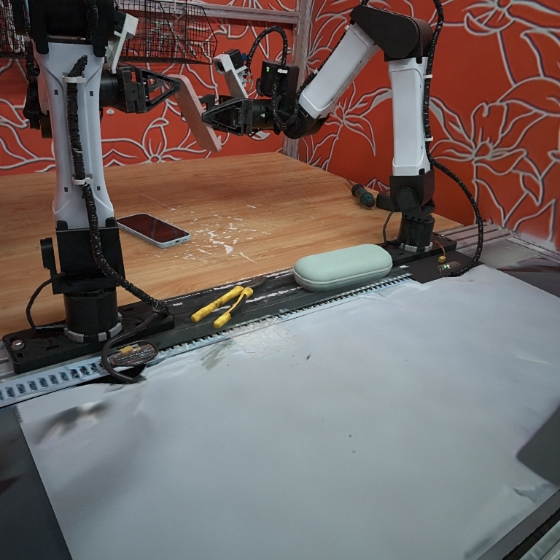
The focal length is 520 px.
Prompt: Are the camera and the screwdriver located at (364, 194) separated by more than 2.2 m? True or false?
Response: False.

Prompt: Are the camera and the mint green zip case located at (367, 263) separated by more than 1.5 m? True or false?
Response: False.

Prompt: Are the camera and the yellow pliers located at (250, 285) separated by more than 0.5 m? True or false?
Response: True.

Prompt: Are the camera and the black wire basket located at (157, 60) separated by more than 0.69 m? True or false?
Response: True.

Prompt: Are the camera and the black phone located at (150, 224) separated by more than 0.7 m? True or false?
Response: True.

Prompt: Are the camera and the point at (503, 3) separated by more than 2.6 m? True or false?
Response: False.

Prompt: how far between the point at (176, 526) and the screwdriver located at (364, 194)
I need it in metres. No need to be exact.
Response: 0.93 m.

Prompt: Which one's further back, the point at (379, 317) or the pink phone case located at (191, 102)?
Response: The pink phone case located at (191, 102).

